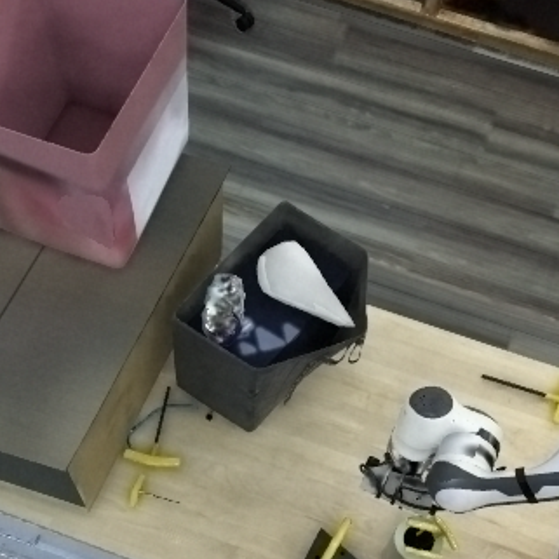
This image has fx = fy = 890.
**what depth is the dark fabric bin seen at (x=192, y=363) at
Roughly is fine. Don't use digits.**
one hundred ninety-three centimetres

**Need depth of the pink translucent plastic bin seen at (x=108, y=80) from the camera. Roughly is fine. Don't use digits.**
two hundred two centimetres

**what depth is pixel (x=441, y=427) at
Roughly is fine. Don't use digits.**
one hundred forty-six centimetres

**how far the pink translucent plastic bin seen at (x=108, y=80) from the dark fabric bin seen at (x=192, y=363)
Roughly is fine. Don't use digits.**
sixty-four centimetres

